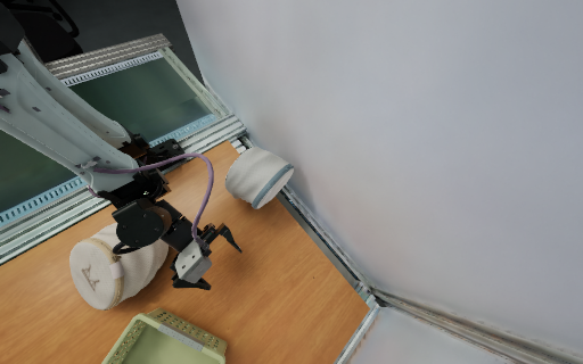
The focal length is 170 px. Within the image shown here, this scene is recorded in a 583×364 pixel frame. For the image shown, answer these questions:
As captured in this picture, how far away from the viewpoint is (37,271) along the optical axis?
1.315ft

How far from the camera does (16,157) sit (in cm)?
48.3

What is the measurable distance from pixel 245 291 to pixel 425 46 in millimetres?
570

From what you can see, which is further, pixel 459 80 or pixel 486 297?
pixel 486 297

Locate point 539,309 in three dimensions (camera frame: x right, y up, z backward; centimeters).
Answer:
(30.5, -15.8, -20.9)

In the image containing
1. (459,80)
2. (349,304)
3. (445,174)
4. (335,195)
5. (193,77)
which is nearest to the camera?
(459,80)

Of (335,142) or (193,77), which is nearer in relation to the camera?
(335,142)

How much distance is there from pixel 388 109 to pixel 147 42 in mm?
1007

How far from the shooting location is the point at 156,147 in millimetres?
525

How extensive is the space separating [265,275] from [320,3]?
559 millimetres

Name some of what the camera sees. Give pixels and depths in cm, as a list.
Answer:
- white laundry bag [255,178]: 40.9 cm

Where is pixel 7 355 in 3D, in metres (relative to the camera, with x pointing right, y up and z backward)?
(-0.583, -0.357, -0.348)

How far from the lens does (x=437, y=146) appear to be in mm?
191

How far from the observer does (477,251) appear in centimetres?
22.6

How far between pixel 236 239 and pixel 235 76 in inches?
18.24

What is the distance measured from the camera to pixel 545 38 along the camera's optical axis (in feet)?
0.359

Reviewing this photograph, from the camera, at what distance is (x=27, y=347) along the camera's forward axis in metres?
0.356

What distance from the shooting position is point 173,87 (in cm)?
65.8
